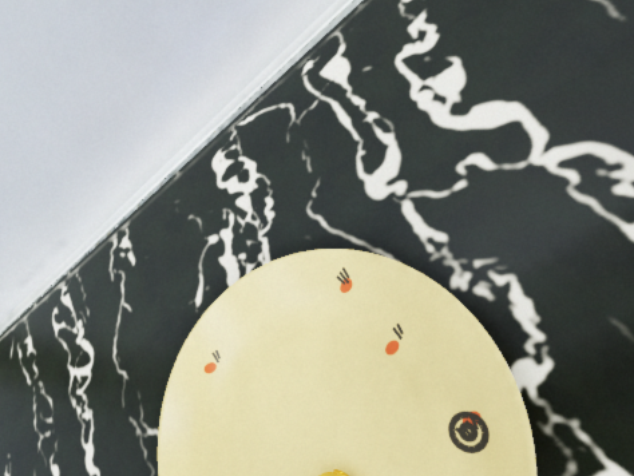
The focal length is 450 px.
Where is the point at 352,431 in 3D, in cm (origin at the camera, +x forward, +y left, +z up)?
(17.5, -1.1, -7.7)

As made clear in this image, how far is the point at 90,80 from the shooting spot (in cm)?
25.7

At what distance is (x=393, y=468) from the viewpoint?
0.537 ft

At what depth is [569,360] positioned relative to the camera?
160 mm

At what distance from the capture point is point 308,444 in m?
0.18

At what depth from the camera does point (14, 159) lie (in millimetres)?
265

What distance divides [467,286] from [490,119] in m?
0.07

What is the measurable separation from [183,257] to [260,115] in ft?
0.31

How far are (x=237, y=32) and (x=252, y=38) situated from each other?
0.01 meters

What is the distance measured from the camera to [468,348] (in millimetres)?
160

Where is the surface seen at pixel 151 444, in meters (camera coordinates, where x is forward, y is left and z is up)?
(0.216, 0.090, -0.110)

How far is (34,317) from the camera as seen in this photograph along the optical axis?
0.31 meters

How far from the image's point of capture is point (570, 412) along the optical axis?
0.15 m

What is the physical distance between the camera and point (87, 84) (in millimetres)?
258

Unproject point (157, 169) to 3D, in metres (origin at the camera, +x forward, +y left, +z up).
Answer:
(0.324, 0.123, 0.049)

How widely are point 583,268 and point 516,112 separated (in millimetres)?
68
